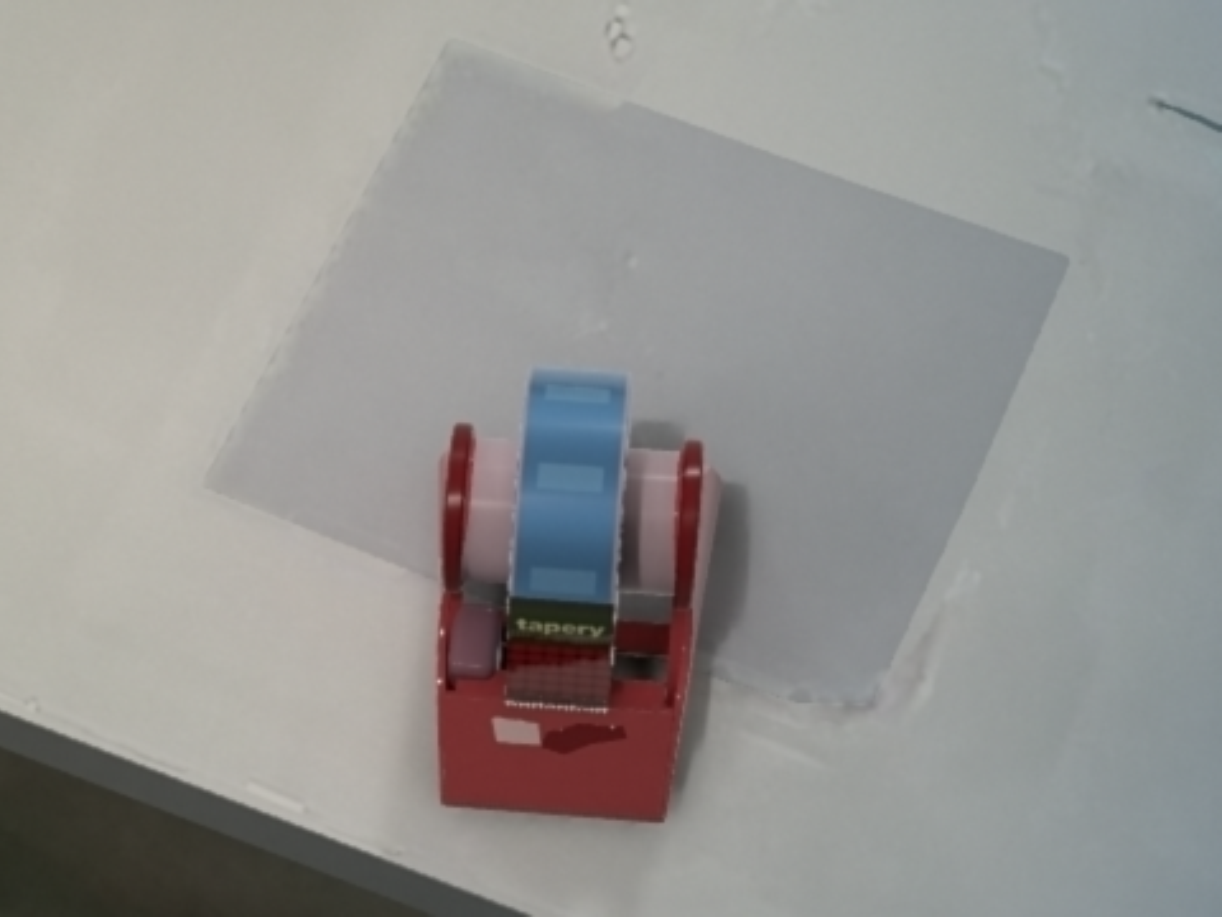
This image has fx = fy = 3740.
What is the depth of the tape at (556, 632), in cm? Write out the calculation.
True span ≈ 11.5 cm
Edge pixels: (553, 815), (588, 369)
Span in pixels = √((588 - 553)² + (815 - 369)²) = 447 px
Distance = focal length · true span / span in pixels = 3740 · 11.5 / 447 = 96.2 cm
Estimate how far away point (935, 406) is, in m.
1.00
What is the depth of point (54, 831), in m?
1.73
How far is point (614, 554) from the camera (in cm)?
89.9
